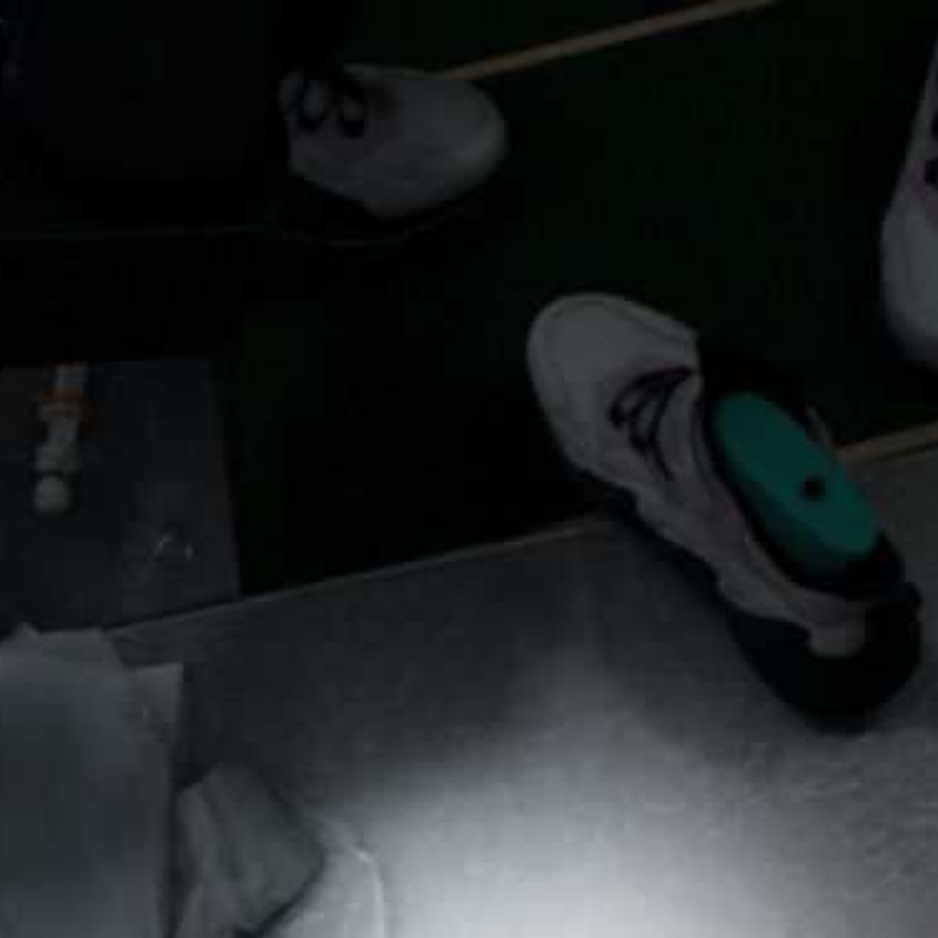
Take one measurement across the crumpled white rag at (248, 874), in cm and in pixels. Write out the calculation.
Physical size: about 7.7 cm
Opposite edges: (245, 935), (253, 775)
Size in the image = sqrt((253 - 245)^2 + (935 - 775)^2) = 160 px
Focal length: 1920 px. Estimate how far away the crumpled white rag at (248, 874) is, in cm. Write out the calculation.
Distance from the camera = focal length * physical size / size in the image = 1920 * 7.7 / 160 = 92.4 cm
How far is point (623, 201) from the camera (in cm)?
110.7
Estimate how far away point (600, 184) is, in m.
1.11
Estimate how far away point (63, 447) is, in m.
1.01
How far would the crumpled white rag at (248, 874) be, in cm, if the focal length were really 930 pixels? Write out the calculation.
Distance from the camera = focal length * physical size / size in the image = 930 * 7.7 / 160 = 44.8 cm
